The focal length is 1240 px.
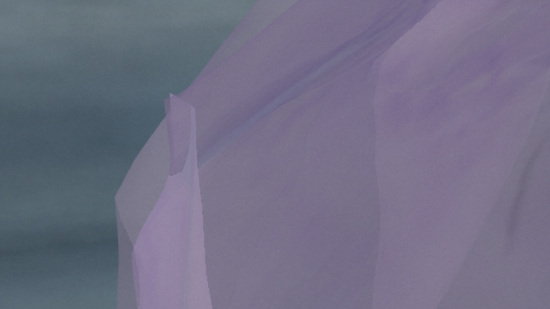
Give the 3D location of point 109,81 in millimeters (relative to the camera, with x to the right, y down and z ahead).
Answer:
(-78, -34, 582)

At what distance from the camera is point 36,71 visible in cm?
56.4

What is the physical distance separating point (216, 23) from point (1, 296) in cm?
17.8

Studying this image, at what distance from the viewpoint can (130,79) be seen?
0.585m

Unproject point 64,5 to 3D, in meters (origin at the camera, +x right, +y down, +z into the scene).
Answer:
(-0.094, -0.067, 0.554)

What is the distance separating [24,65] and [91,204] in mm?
122

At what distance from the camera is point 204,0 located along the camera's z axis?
1.872ft

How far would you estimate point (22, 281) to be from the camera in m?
0.630

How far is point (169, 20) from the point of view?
56.6 centimetres

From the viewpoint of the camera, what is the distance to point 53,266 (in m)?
0.643

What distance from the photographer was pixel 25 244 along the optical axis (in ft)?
2.146

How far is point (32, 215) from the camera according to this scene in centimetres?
65.4

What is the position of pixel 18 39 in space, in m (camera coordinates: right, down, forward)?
(-0.114, -0.051, 0.550)

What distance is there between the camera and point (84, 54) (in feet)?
1.850
